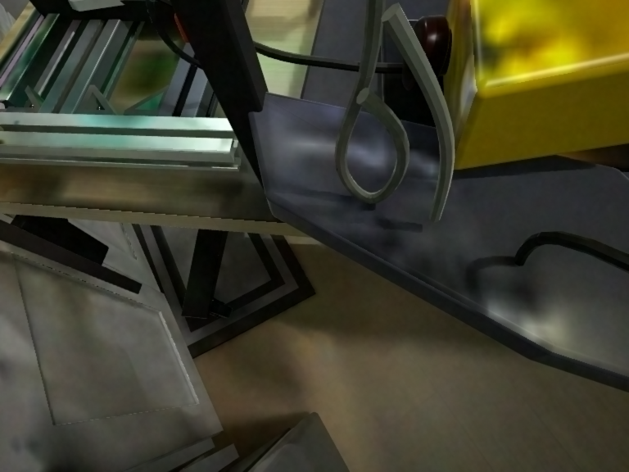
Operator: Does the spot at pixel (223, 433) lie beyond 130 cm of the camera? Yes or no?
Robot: No
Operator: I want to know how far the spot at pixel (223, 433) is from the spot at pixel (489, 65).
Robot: About 102.4 cm
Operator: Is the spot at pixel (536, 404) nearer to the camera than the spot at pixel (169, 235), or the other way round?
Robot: The spot at pixel (536, 404)
